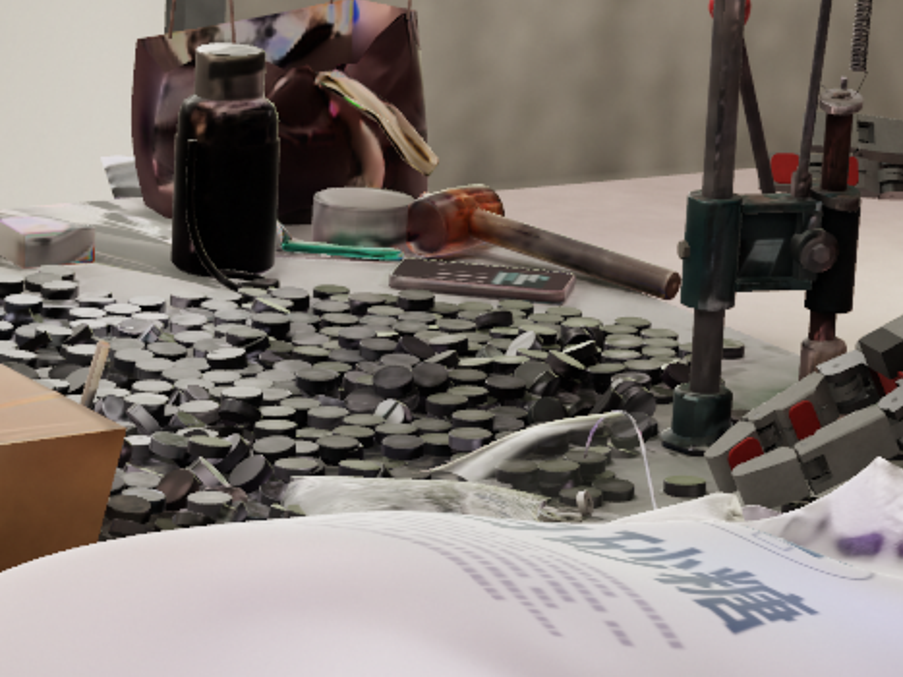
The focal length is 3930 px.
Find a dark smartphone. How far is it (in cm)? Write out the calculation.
Pixel: (476, 287)
Edge pixels: (390, 272), (574, 290)
Apparent size = sqrt((574 - 390)^2 + (290 - 272)^2) = 185 px
Real size: about 17.2 cm
Depth = focal length * real size / apparent size = 3930 * 17.2 / 185 = 365.4 cm
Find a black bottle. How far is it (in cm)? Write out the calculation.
Pixel: (217, 229)
Edge pixels: (222, 285), (230, 44)
Apparent size = sqrt((230 - 222)^2 + (285 - 44)^2) = 241 px
Real size: about 22.6 cm
Depth = focal length * real size / apparent size = 3930 * 22.6 / 241 = 368.5 cm
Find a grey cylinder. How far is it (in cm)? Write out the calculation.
Pixel: (335, 206)
Edge pixels: (313, 210), (407, 223)
Apparent size = sqrt((407 - 313)^2 + (223 - 210)^2) = 95 px
Real size: about 9.2 cm
Depth = focal length * real size / apparent size = 3930 * 9.2 / 95 = 380.6 cm
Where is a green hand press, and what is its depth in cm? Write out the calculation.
Pixel: (805, 231)
Edge pixels: (686, 212), (858, 226)
Apparent size = sqrt((858 - 686)^2 + (226 - 212)^2) = 173 px
Real size: about 14.4 cm
Depth = focal length * real size / apparent size = 3930 * 14.4 / 173 = 327.1 cm
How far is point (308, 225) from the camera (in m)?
3.906
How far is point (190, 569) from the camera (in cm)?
219.5
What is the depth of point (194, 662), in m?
2.111
